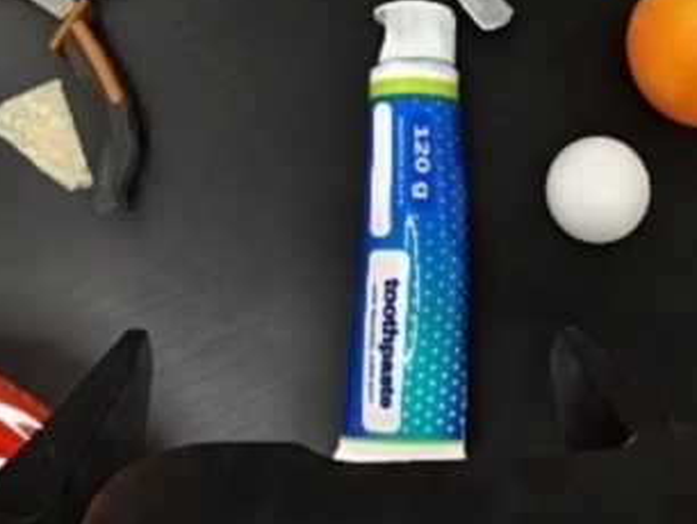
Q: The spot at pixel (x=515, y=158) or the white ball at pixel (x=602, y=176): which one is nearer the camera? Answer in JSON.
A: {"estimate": "white ball at pixel (x=602, y=176)"}
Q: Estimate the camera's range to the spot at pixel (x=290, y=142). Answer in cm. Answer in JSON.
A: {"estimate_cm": 27.9}
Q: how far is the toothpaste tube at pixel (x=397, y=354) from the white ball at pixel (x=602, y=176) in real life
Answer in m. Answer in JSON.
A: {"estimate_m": 0.095}
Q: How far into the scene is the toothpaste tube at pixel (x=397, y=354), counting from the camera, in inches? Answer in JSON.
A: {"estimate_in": 9.9}
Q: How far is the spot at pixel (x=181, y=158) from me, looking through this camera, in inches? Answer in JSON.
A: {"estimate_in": 10.9}
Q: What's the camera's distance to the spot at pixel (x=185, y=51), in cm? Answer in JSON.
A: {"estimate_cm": 27.9}
